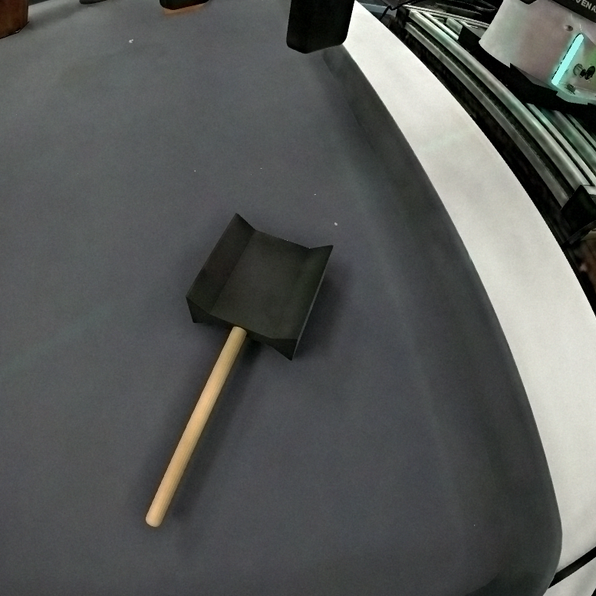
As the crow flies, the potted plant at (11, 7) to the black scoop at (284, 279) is 54.8 cm.
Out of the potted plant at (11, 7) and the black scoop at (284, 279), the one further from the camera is the potted plant.
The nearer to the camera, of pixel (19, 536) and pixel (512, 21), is pixel (19, 536).
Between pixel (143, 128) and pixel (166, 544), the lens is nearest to pixel (166, 544).
